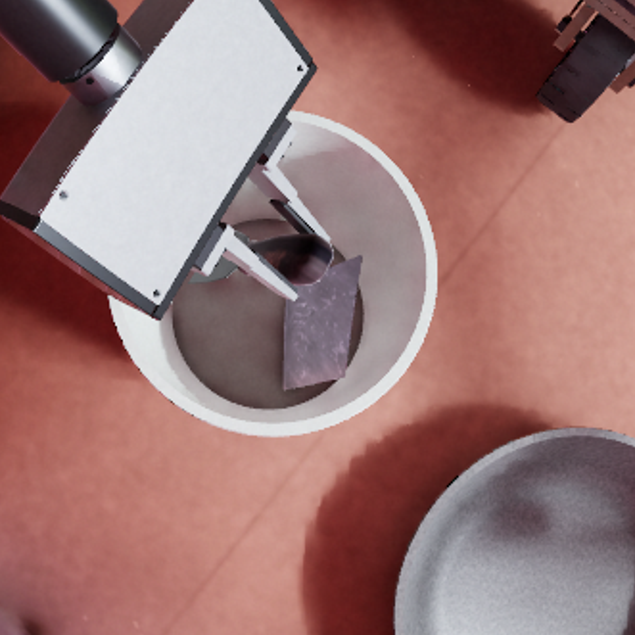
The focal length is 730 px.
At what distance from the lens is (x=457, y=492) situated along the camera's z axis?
0.58 meters

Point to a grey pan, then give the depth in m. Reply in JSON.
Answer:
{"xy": [536, 605], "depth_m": 0.620}

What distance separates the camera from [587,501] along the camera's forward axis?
63.9 cm

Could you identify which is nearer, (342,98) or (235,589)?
(235,589)

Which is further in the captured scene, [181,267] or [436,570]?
[436,570]

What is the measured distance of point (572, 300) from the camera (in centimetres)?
67.3

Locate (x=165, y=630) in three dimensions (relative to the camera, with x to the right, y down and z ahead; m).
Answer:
(-0.139, 0.272, 0.596)

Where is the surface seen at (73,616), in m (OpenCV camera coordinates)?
(-0.220, 0.263, 0.591)

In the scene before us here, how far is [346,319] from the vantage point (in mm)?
534

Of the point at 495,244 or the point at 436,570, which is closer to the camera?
the point at 436,570

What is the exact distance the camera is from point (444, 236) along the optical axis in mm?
672

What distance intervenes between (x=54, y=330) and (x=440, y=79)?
0.44m

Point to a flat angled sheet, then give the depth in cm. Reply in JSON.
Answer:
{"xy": [307, 332], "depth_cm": 59.3}

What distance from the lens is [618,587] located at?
628 millimetres

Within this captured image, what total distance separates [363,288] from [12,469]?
1.160 feet

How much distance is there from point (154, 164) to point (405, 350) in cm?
21.4

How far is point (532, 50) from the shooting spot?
0.71 meters

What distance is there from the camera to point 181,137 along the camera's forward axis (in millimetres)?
315

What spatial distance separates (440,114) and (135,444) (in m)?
0.42
